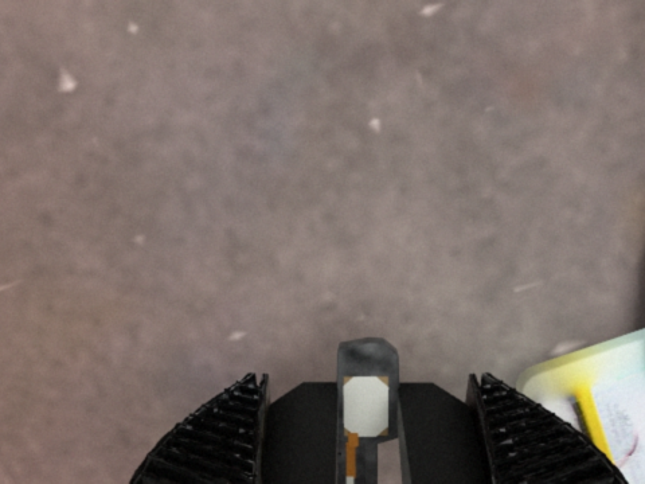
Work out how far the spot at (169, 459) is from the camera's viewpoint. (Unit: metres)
approximately 0.116 m
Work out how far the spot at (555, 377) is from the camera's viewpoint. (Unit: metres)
approximately 0.179 m
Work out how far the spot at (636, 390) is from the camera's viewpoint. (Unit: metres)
approximately 0.179 m
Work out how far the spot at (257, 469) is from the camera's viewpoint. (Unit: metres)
approximately 0.110 m
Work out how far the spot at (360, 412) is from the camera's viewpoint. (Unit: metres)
approximately 0.143 m
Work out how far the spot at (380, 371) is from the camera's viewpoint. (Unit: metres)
approximately 0.141 m
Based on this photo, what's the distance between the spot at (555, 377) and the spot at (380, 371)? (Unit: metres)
approximately 0.071 m
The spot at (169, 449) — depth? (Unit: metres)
approximately 0.115 m
